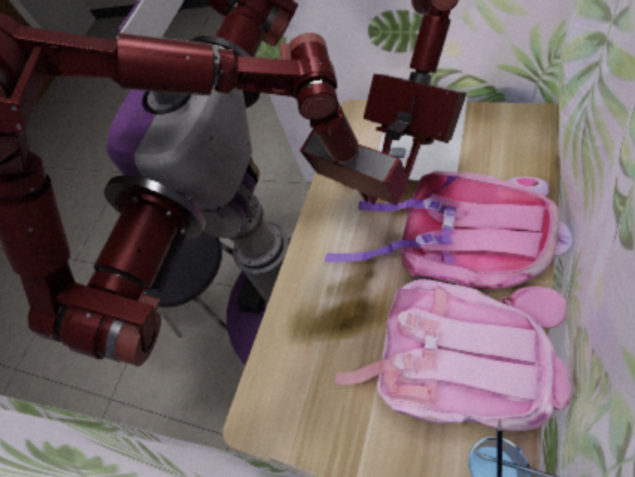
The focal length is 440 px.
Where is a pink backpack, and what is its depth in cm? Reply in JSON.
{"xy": [452, 358], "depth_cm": 84.8}
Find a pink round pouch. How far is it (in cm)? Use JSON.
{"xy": [547, 312], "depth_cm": 86.2}
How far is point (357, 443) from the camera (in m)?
0.861
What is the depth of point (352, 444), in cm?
86.2
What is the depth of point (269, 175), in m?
2.291
